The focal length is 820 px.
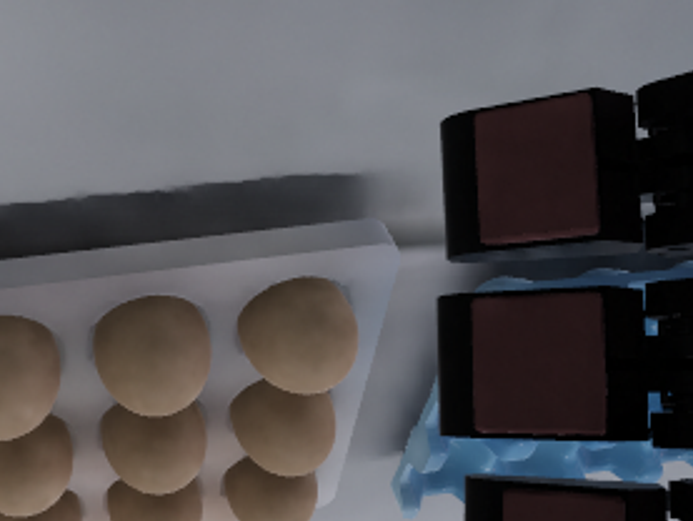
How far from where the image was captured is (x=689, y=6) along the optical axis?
0.996ft

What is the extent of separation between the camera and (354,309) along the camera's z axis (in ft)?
1.009

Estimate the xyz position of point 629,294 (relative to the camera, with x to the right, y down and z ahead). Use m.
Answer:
(0.046, 0.006, 0.151)

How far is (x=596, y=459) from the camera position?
1.539 feet

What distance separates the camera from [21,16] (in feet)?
0.723

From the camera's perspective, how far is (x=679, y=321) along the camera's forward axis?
150 mm

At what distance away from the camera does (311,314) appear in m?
0.279

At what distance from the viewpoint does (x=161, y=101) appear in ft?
0.833

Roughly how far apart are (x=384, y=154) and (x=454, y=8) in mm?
53

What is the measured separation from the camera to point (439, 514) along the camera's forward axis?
1.658 feet

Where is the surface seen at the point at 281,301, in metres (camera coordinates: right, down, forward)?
(-0.023, 0.014, 0.282)

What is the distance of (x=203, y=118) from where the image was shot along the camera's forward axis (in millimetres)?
264

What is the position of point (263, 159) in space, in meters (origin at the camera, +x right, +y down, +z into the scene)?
(-0.029, -0.034, 0.283)
